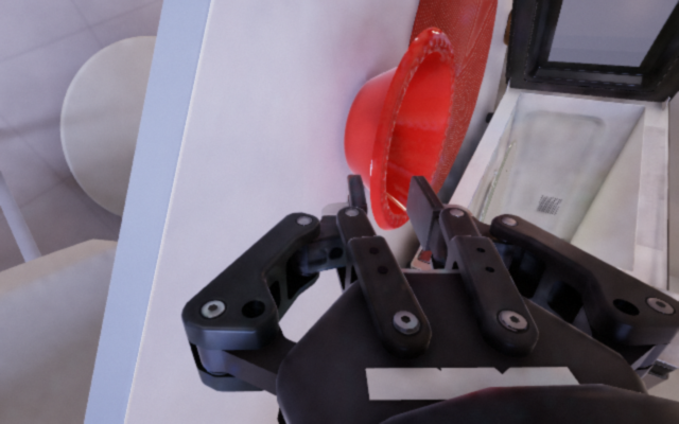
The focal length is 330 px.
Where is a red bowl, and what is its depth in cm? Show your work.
Location: (379, 142)
Endpoints: (374, 217), (420, 32)
Span in pixels = √((420 − 374)² + (217 − 32)²) = 191 px
True span ≈ 11.7 cm
Distance from the camera = focal length × true span ÷ span in pixels = 330 × 11.7 ÷ 191 = 20.2 cm
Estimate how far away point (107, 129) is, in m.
0.740
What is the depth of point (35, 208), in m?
0.690
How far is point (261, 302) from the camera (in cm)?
8.6
